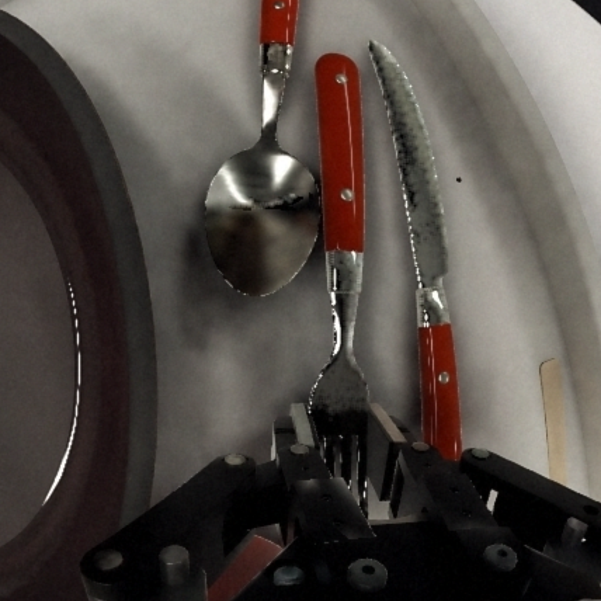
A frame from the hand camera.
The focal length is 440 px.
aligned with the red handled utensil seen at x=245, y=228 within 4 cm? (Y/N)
N.

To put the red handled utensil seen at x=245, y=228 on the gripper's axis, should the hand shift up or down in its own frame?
Up.

